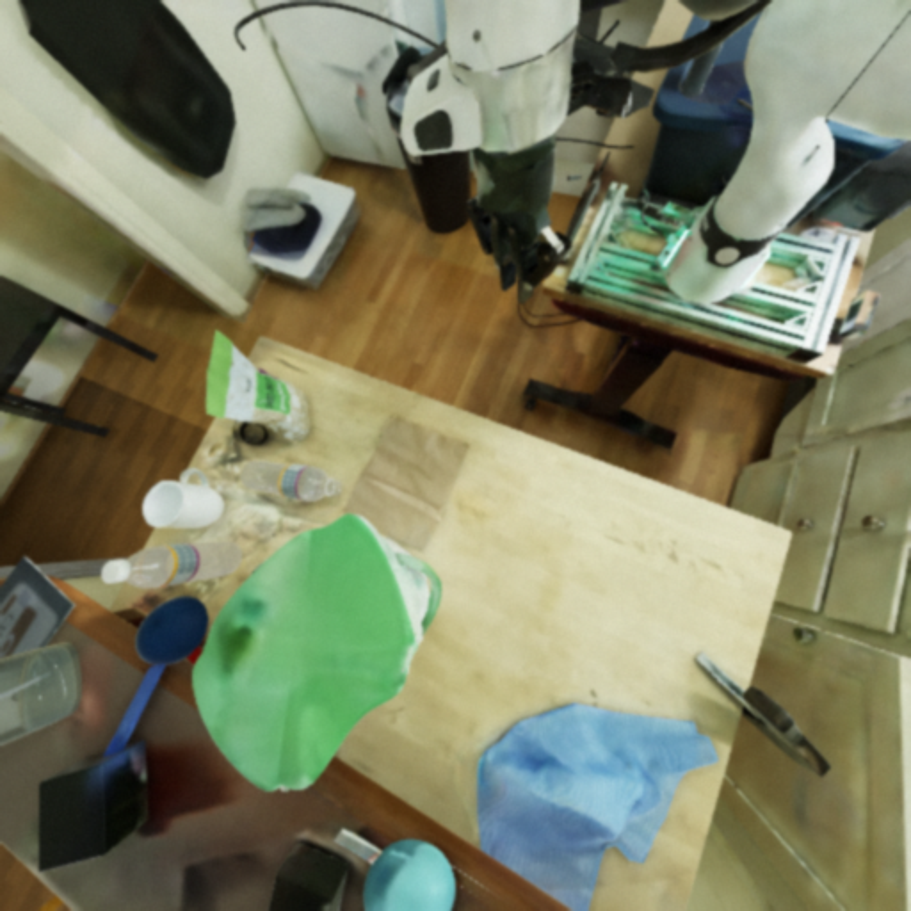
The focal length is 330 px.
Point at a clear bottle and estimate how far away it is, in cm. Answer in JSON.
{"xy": [273, 475], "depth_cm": 59.7}
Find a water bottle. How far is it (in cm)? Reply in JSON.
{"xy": [177, 564], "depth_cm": 50.6}
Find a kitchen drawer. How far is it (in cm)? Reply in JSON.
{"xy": [819, 486], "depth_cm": 94.3}
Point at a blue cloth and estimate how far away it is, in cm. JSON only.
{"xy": [600, 774], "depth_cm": 45.9}
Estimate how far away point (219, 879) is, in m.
0.39
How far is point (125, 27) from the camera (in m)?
1.05
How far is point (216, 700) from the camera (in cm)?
36.8
